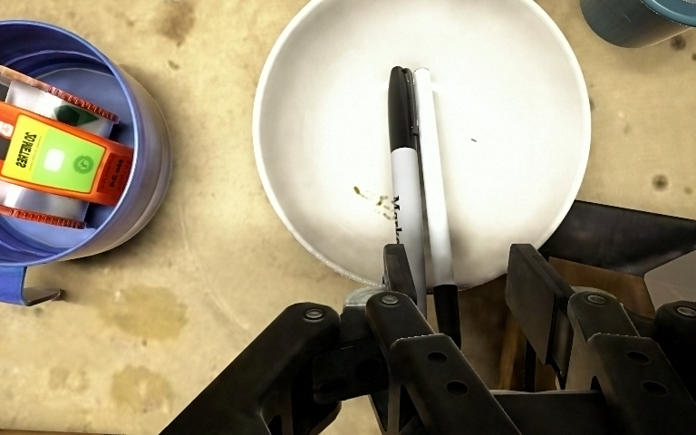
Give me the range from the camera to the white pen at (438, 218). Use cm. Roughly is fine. 21 cm.
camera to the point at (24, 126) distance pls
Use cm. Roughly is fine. 20 cm.
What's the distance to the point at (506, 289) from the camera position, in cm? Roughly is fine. 17 cm.
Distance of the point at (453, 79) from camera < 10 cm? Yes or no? No.
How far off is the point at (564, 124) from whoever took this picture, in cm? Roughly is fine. 22 cm.
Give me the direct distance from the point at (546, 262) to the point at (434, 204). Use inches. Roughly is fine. 3 in.
